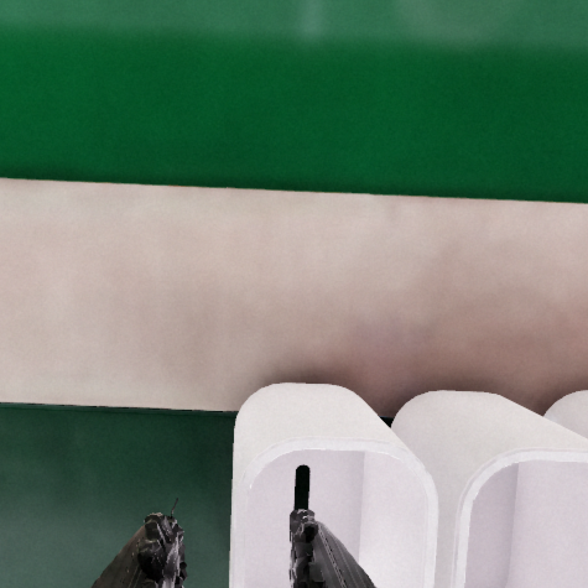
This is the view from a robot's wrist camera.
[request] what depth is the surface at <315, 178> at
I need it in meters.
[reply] 0.136m
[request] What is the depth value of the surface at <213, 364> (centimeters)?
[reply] 13.0cm
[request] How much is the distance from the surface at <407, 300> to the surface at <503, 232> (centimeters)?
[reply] 2.2cm
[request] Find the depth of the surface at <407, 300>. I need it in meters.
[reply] 0.133m
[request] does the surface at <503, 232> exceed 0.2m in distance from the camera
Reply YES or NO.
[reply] NO
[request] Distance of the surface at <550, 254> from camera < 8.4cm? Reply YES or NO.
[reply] NO
